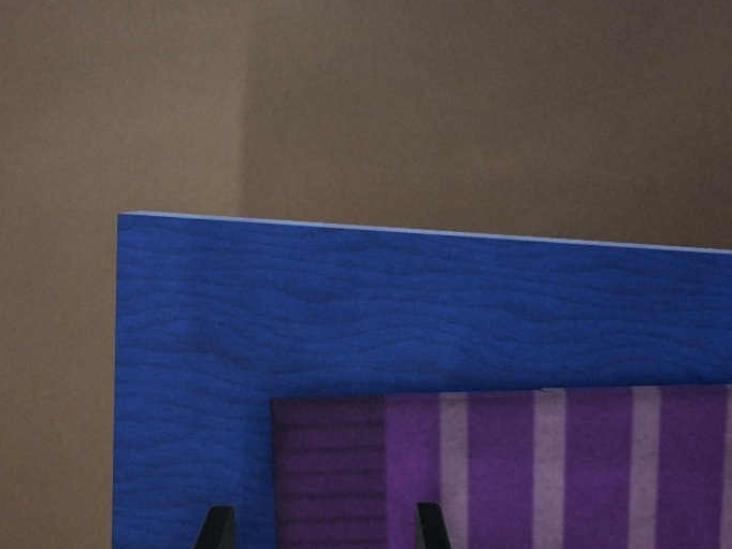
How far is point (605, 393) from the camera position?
0.184 m

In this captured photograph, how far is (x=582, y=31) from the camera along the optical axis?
27.1cm

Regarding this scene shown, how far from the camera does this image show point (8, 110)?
0.270m

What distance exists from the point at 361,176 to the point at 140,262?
0.120 metres

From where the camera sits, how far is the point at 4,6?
0.867 feet

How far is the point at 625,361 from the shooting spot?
0.615ft

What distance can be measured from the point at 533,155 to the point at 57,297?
21.3 centimetres

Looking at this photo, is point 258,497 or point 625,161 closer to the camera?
point 258,497

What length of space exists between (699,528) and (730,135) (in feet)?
0.552

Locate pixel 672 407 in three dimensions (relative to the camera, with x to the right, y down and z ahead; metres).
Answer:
(0.086, 0.037, 0.185)

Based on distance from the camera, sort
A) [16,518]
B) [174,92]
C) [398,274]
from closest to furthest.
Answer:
[398,274] → [174,92] → [16,518]

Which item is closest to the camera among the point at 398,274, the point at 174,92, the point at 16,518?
the point at 398,274

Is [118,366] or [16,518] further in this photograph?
[16,518]

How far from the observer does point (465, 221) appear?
28.0 centimetres

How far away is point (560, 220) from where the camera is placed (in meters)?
0.281

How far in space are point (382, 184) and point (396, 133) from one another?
0.071ft

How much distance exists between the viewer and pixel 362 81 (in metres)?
0.272

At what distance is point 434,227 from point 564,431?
0.387ft

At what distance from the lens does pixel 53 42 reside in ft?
0.875

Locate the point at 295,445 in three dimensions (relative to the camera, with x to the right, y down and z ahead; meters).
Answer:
(-0.020, 0.048, 0.184)

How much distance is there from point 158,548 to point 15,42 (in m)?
0.209

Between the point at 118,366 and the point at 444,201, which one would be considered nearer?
the point at 118,366

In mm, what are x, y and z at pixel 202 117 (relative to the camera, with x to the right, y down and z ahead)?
(-68, -66, 272)
